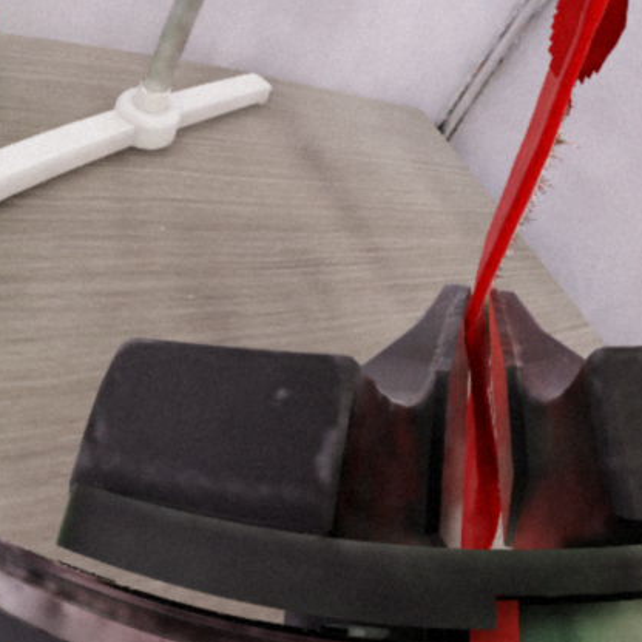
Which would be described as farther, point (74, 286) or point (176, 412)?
point (74, 286)

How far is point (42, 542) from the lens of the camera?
236 mm

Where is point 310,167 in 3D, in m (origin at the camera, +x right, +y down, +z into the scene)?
(-0.013, -0.150, 0.531)

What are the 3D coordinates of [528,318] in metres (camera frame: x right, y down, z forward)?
(0.044, 0.000, 0.110)

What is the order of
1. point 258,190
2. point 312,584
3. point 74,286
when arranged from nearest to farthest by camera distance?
point 312,584
point 74,286
point 258,190

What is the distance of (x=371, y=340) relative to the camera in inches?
16.26

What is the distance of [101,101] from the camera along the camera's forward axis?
0.458 meters

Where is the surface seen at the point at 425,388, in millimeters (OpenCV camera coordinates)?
(14, 9, 75)

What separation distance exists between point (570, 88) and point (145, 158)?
1.350 feet

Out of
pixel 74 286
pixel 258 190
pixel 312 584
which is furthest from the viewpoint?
pixel 258 190

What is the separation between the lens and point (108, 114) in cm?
41.4

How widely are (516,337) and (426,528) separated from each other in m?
0.044

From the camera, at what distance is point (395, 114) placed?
0.698 meters

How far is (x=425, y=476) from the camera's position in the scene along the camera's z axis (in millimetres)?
72

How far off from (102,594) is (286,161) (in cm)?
51.2

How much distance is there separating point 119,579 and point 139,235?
0.233 metres

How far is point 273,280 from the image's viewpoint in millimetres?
414

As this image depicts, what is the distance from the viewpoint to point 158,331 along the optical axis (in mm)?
344

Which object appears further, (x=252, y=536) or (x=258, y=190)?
(x=258, y=190)

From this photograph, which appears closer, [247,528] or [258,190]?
[247,528]

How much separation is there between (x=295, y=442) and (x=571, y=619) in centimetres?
1.9

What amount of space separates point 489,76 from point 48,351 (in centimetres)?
67.1

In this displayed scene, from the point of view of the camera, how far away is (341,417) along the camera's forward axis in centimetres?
3.5
